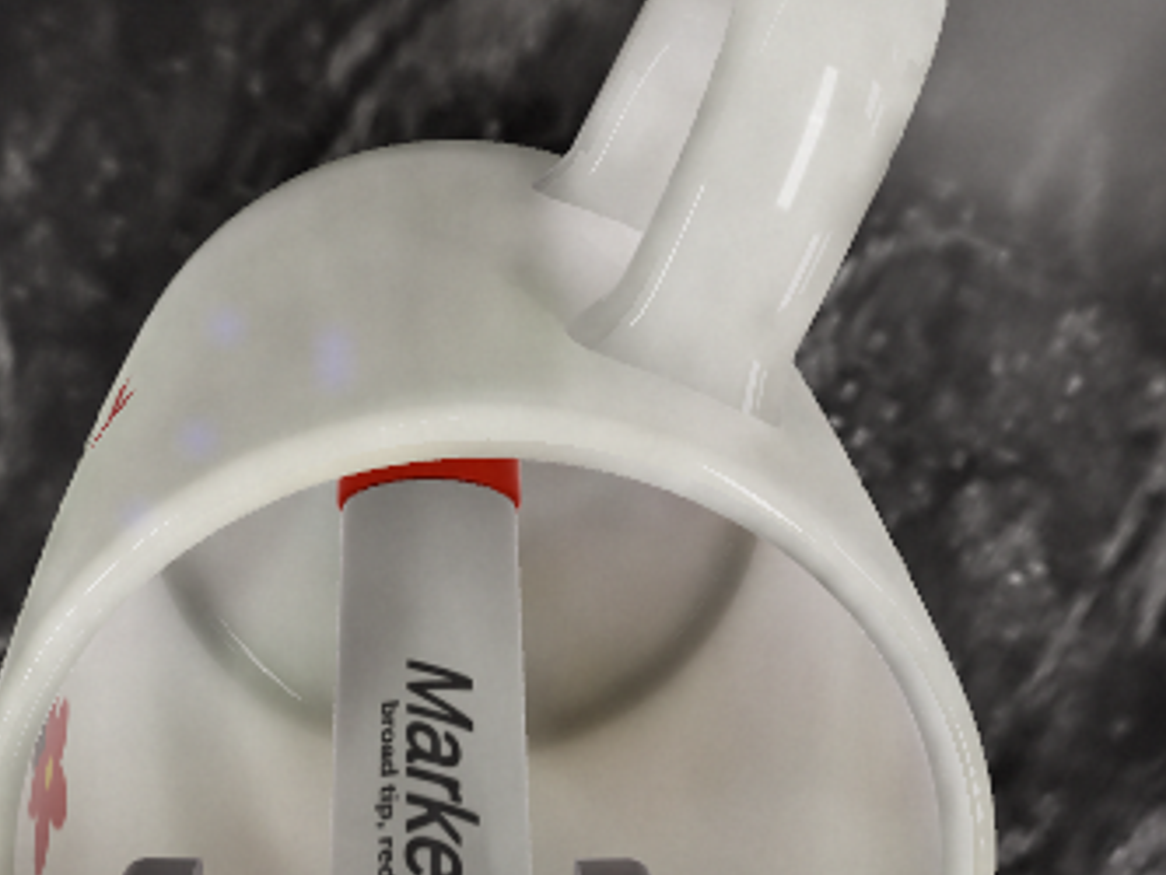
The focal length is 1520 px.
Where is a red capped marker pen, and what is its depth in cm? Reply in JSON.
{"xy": [442, 593], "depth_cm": 16.8}
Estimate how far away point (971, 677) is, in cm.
24.1
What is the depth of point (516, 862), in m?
0.153
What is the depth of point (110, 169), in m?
0.219
